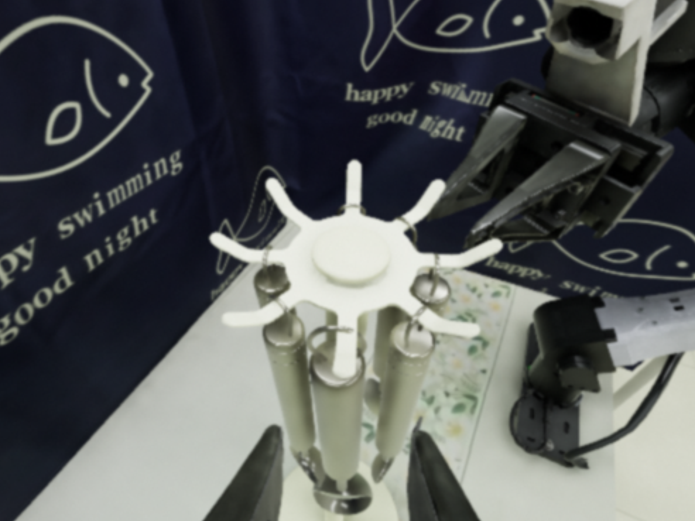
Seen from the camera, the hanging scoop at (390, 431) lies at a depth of 0.173 meters.
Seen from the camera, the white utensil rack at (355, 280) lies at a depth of 0.124 meters.
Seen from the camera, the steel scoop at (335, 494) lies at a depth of 0.228 meters.
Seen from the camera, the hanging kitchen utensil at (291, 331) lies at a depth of 0.126 meters.
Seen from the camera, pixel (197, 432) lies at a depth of 0.482 meters.
